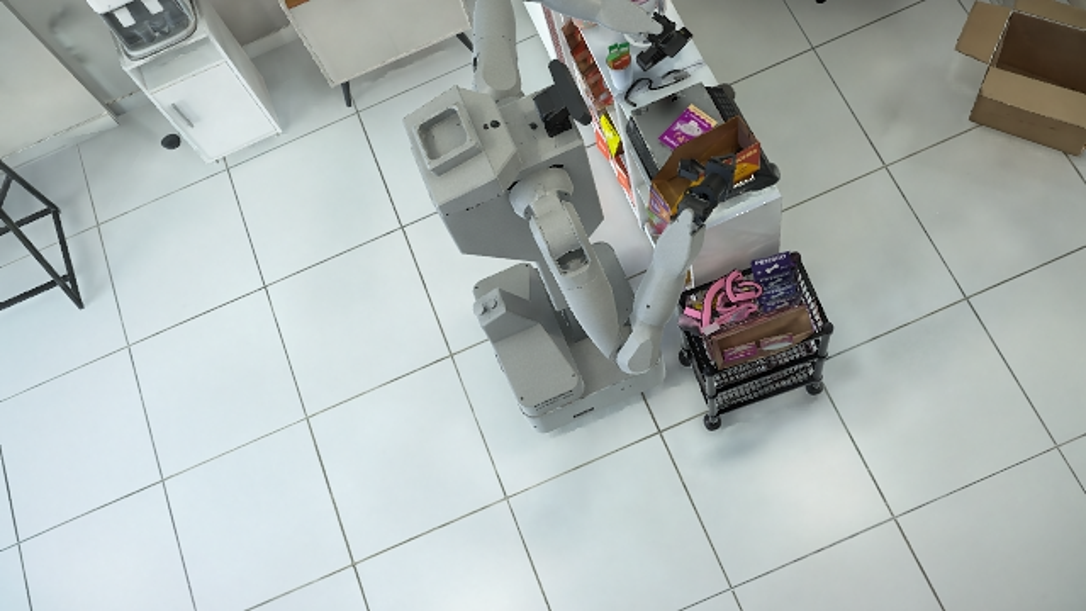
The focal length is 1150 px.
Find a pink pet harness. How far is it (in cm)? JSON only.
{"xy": [733, 308], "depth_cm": 341.5}
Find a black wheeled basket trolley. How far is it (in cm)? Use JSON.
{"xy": [813, 357], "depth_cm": 358.8}
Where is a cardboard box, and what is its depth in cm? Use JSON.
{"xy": [794, 319], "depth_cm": 344.8}
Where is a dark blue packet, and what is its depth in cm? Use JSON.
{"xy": [761, 263], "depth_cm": 346.4}
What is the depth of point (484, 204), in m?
2.778
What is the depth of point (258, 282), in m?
4.413
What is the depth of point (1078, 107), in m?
3.738
